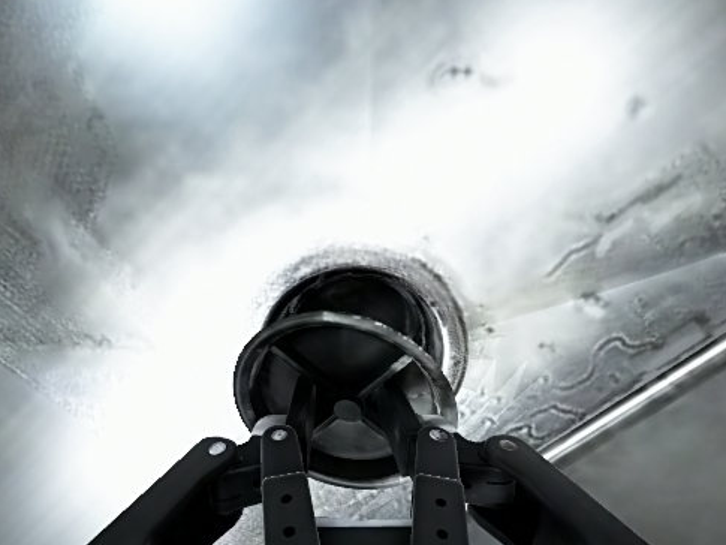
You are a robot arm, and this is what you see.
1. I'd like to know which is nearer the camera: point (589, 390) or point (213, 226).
Point (213, 226) is closer to the camera.
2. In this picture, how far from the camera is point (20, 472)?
Point (20, 472) sits about 17.1 centimeters away.
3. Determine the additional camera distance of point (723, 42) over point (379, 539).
Point (723, 42) is 7.3 centimeters farther back.
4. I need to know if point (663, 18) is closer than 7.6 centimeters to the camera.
no
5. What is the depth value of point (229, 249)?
Depth: 15.8 centimeters.
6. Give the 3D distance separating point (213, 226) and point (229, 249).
I'd say 1.2 centimeters.
